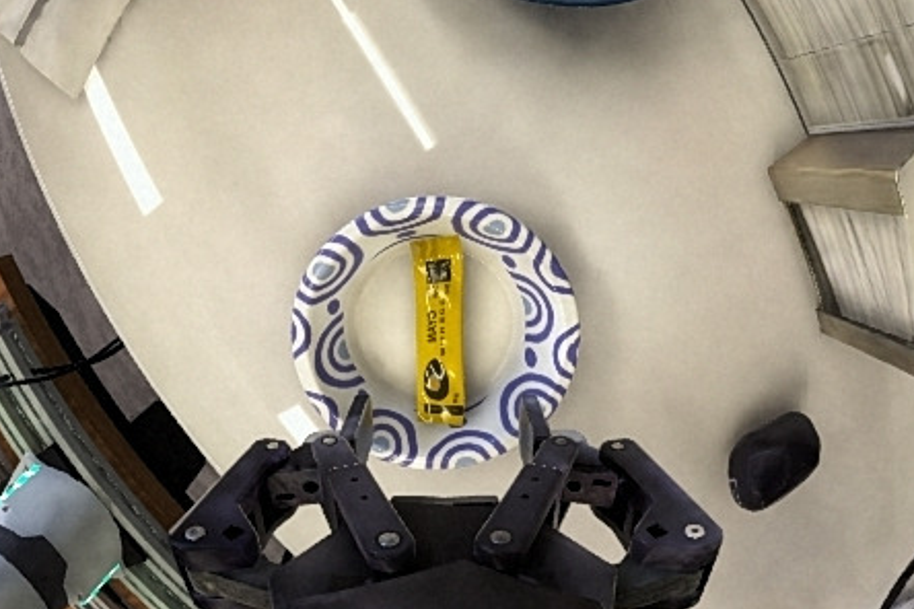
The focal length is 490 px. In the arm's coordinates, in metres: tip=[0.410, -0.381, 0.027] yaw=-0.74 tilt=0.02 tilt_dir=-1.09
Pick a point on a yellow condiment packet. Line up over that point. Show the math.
Yellow condiment packet: at (433, 371)
Going straight down, the gripper lands at: (443, 362)
Error right in the image ≈ -0.005 m
Error up in the image ≈ -0.006 m
Image right, in the arm's axes = (cos(yaw), sin(yaw)) = (cos(-0.74), sin(-0.74)) = (0.738, -0.674)
Image up, in the arm's axes = (-sin(yaw), cos(yaw)) = (0.674, 0.738)
Move = error right · image right + error up · image up = -0.005 · (0.738, -0.674) + (-0.006) · (0.674, 0.738) = (-0.008, -0.001) m
New position = tip + move = (0.410, -0.381) + (-0.008, -0.001) = (0.402, -0.382) m
Distance to move = √((-0.008)² + (-0.001)²) = 0.008 m
Lined up before moving (within 0.02 m)? 0.008 < 0.02, so yes
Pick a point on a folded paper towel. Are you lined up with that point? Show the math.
Folded paper towel: at (62, 23)
Going straight down, the gripper lands at: (443, 362)
Error right in the image ≈ -0.261 m
Error up in the image ≈ 0.216 m
Image right, in the arm's axes = (cos(yaw), sin(yaw)) = (cos(-0.74), sin(-0.74)) = (0.738, -0.674)
Image up, in the arm's axes = (-sin(yaw), cos(yaw)) = (0.674, 0.738)
Move = error right · image right + error up · image up = -0.261 · (0.738, -0.674) + 0.216 · (0.674, 0.738) = (-0.047, 0.335) m
New position = tip + move = (0.410, -0.381) + (-0.047, 0.335) = (0.363, -0.046) m
Distance to move = √((-0.047)² + 0.335²) = 0.338 m
Lined up (within 0.02 m)? 0.338 ≥ 0.02, so no
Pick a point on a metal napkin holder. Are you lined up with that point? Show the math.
Metal napkin holder: at (799, 180)
Going straight down, the gripper lands at: (443, 362)
Error right in the image ≈ 0.214 m
Error up in the image ≈ 0.104 m
Image right, in the arm's axes = (cos(yaw), sin(yaw)) = (cos(-0.74), sin(-0.74)) = (0.738, -0.674)
Image up, in the arm's axes = (-sin(yaw), cos(yaw)) = (0.674, 0.738)
Move = error right · image right + error up · image up = 0.214 · (0.738, -0.674) + 0.104 · (0.674, 0.738) = (0.228, -0.067) m
New position = tip + move = (0.410, -0.381) + (0.228, -0.067) = (0.638, -0.448) m
Distance to move = √(0.228² + (-0.067)²) = 0.238 m
Lined up (within 0.02 m)? 0.238 ≥ 0.02, so no
